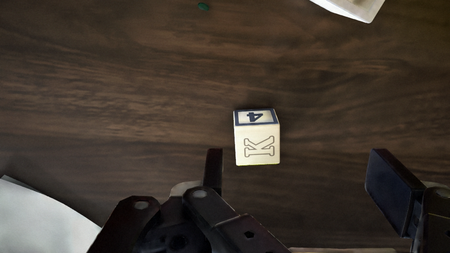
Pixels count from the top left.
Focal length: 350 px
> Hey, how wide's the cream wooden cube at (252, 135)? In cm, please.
Around 3 cm, I'd say.
